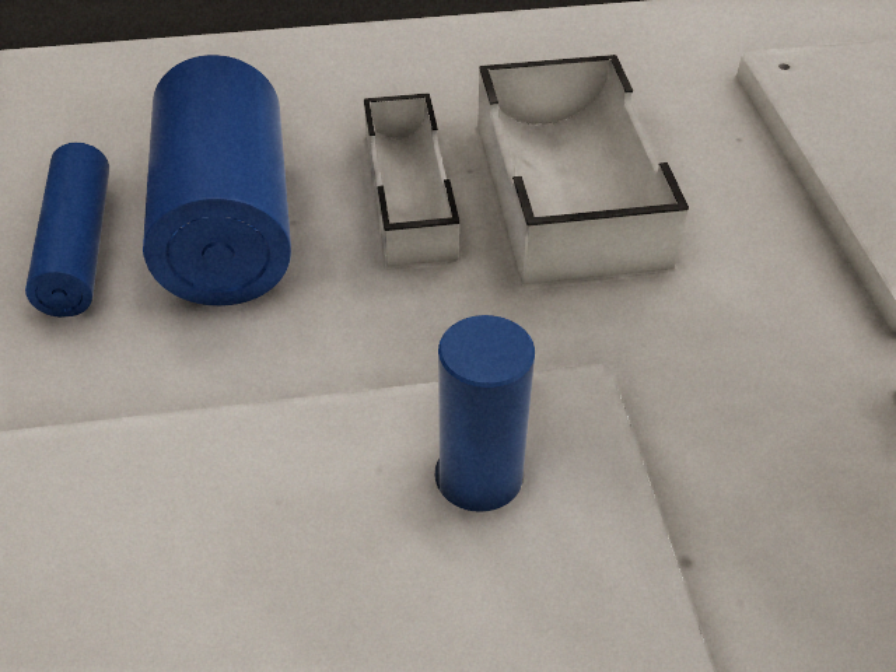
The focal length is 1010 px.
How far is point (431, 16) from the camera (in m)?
0.343
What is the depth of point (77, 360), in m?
0.230
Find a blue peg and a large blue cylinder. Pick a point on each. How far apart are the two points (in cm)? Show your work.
Blue peg: pixel (483, 396), depth ≈ 16.3 cm
Large blue cylinder: pixel (220, 245), depth ≈ 22.7 cm
Gap in the image plane ≈ 6.5 cm
Depth gap = 22.7 - 16.3 = 6.4 cm
Total distance = √(gap in the image plane² + depth gap²) = √(6.5² + 6.4²) = 9.1 cm
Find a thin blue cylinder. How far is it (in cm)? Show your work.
Pixel: (65, 200)
Edge pixels: (38, 223), (100, 235)
Apparent span = √((100 - 38)² + (235 - 223)²) = 63 px
Actual span ≈ 1.4 cm
Depth = focal length · actual span / apparent span = 1010 · 1.4 / 63 = 22.4 cm
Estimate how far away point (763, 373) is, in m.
0.228
